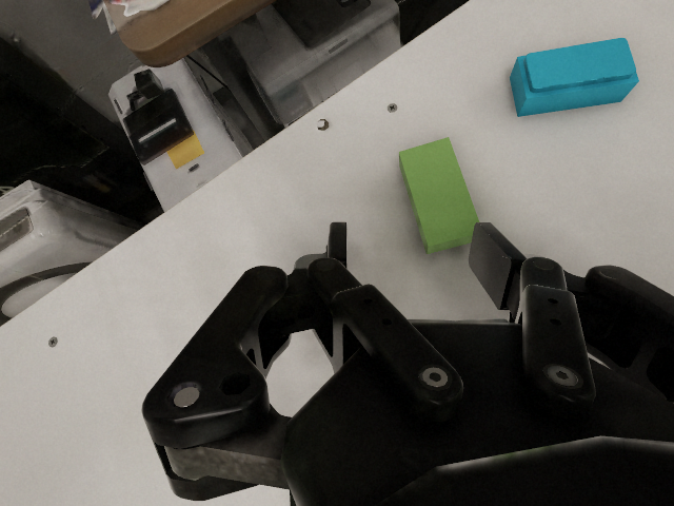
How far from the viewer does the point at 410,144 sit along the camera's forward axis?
0.25 meters

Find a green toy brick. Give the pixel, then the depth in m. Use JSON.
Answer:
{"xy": [438, 222], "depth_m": 0.210}

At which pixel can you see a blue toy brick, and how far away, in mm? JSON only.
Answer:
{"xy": [587, 69], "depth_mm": 215}

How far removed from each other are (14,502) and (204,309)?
0.17m

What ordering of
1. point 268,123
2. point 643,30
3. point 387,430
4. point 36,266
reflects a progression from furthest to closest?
1. point 268,123
2. point 36,266
3. point 643,30
4. point 387,430

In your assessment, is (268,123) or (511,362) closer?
(511,362)

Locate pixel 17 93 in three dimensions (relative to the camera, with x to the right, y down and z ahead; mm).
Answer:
(-684, -342, 787)

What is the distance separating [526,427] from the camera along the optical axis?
0.07m

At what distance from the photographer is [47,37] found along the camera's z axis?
0.93m

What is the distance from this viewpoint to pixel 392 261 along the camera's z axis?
9.20 inches

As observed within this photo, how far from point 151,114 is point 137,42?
1.588ft

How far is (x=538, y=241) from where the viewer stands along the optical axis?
0.22m

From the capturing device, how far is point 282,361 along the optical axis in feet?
0.76

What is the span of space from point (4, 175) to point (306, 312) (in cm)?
115.2

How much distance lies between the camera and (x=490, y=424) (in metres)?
0.07

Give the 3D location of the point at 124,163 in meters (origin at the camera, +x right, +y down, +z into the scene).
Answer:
(-0.628, -0.264, 1.081)

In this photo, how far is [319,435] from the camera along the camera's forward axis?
0.07 meters

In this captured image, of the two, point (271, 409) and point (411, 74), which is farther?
point (411, 74)

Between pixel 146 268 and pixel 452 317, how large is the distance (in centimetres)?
21.7
